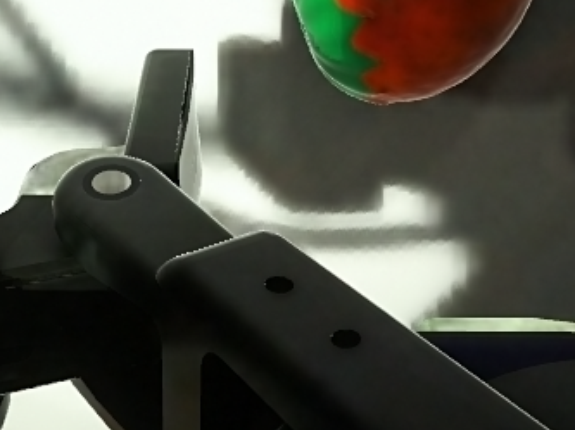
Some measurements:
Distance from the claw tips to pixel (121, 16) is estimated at 0.092 m.
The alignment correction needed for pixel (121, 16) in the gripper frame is 0.058 m left and 0.018 m down.
